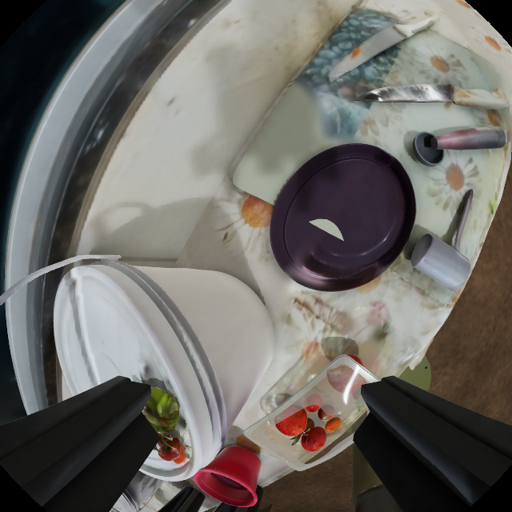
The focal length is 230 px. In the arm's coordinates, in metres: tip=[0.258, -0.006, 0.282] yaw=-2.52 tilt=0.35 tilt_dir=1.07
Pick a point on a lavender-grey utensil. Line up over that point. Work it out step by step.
Lavender-grey utensil: pixel (446, 262)
Where the gripper would land: (311, 299)
Error right in the image ≈ 0.140 m
Error up in the image ≈ 0.043 m
Image right, in the arm's axes = (cos(yaw), sin(yaw)) = (cos(-2.52), sin(-2.52)) = (-0.813, -0.582)
Image up, in the arm's axes = (-sin(yaw), cos(yaw)) = (0.582, -0.813)
Move = error right * image right + error up * image up = 0.140 * (-0.813, -0.582) + 0.043 * (0.582, -0.813) = (-0.089, -0.116) m
Goal = tip + move = (0.258, -0.006) + (-0.089, -0.116) = (0.169, -0.122) m
Distance to move = sqrt((-0.089)^2 + (-0.116)^2) = 0.146 m
Lined up before the move (within 0.02 m)? 0.146 >= 0.02, so no
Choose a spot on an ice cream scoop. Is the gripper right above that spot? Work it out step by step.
Ice cream scoop: pixel (429, 156)
Where the gripper would land: (311, 299)
Error right in the image ≈ 0.152 m
Error up in the image ≈ 0.168 m
Image right, in the arm's axes = (cos(yaw), sin(yaw)) = (cos(-2.52), sin(-2.52)) = (-0.813, -0.582)
Image up, in the arm's axes = (-sin(yaw), cos(yaw)) = (0.582, -0.813)
Move = error right * image right + error up * image up = 0.152 * (-0.813, -0.582) + 0.168 * (0.582, -0.813) = (-0.026, -0.225) m
Goal = tip + move = (0.258, -0.006) + (-0.026, -0.225) = (0.232, -0.231) m
Distance to move = sqrt((-0.026)^2 + (-0.225)^2) = 0.226 m
Lined up (within 0.02 m)? 0.226 >= 0.02, so no
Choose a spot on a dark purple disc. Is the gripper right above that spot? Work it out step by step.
Dark purple disc: pixel (350, 198)
Where the gripper would land: (311, 299)
Error right in the image ≈ 0.045 m
Error up in the image ≈ 0.113 m
Image right, in the arm's axes = (cos(yaw), sin(yaw)) = (cos(-2.52), sin(-2.52)) = (-0.813, -0.582)
Image up, in the arm's axes = (-sin(yaw), cos(yaw)) = (0.582, -0.813)
Move = error right * image right + error up * image up = 0.045 * (-0.813, -0.582) + 0.113 * (0.582, -0.813) = (0.029, -0.118) m
Goal = tip + move = (0.258, -0.006) + (0.029, -0.118) = (0.287, -0.124) m
Distance to move = sqrt(0.029^2 + (-0.118)^2) = 0.122 m
Lined up (within 0.02 m)? 0.122 >= 0.02, so no
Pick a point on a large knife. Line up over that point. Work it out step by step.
Large knife: pixel (416, 94)
Where the gripper would land: (311, 299)
Error right in the image ≈ 0.158 m
Error up in the image ≈ 0.262 m
Image right, in the arm's axes = (cos(yaw), sin(yaw)) = (cos(-2.52), sin(-2.52)) = (-0.813, -0.582)
Image up, in the arm's axes = (-sin(yaw), cos(yaw)) = (0.582, -0.813)
Move = error right * image right + error up * image up = 0.158 * (-0.813, -0.582) + 0.262 * (0.582, -0.813) = (0.024, -0.305) m
Goal = tip + move = (0.258, -0.006) + (0.024, -0.305) = (0.282, -0.311) m
Distance to move = sqrt(0.024^2 + (-0.305)^2) = 0.306 m
Lined up before the move (within 0.02 m)? 0.306 >= 0.02, so no
